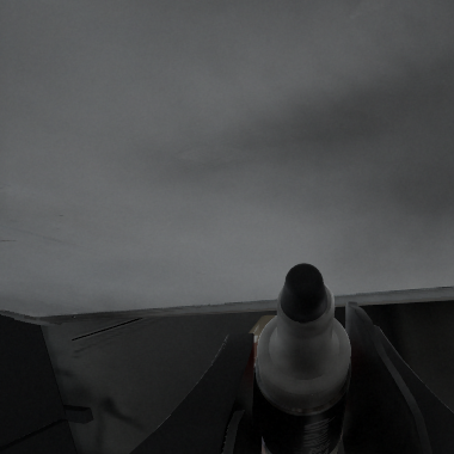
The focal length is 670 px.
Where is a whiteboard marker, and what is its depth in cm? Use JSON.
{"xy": [312, 335], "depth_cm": 8.3}
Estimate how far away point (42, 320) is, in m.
0.597
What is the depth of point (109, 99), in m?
0.177
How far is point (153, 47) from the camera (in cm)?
15.0
